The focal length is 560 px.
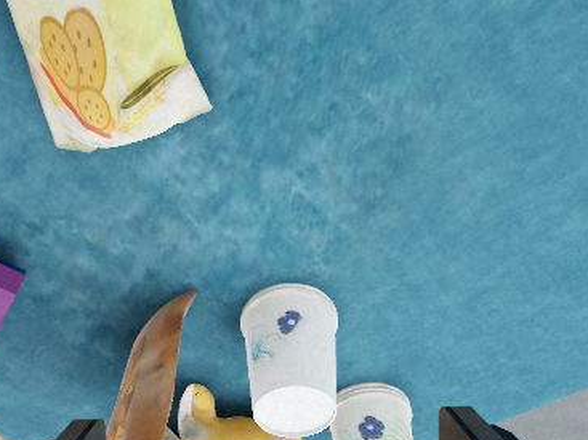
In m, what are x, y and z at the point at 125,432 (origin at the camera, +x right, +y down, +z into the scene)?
(-0.103, 0.131, 0.322)

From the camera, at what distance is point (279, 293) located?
402 mm

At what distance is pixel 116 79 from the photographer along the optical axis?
11.04 inches

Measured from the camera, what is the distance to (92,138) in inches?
11.85

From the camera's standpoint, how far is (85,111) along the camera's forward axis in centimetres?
28.8

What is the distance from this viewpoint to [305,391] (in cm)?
34.7

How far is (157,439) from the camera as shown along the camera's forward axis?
11.58 inches

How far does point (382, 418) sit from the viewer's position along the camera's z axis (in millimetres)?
448

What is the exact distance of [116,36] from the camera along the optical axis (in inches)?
10.71
